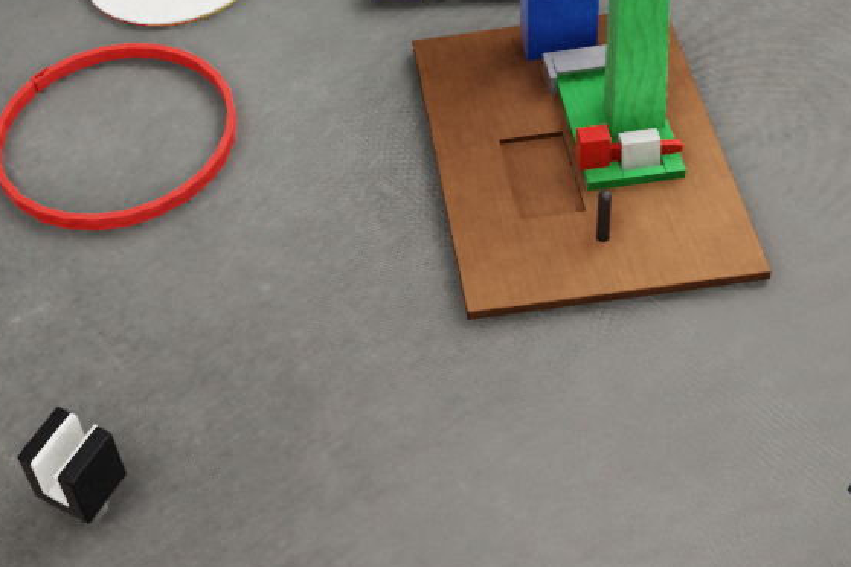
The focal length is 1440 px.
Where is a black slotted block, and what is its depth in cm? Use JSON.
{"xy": [58, 453], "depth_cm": 56.1}
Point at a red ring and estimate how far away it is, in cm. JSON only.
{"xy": [197, 186], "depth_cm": 70.3}
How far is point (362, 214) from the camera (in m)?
0.69
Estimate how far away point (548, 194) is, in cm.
67.6
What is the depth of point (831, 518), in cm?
54.8
